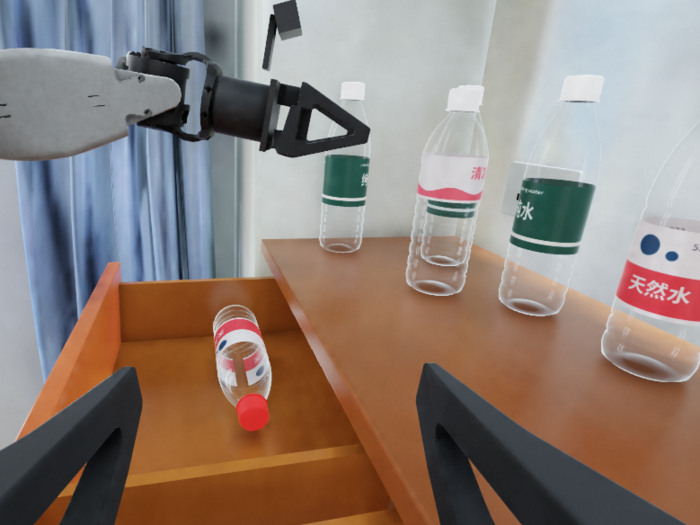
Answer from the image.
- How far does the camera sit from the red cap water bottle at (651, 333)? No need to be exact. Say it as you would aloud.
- Fourteen inches
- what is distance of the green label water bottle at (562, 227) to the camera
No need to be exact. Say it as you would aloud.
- Seventeen inches
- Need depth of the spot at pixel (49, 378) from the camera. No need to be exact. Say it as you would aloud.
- Twelve inches
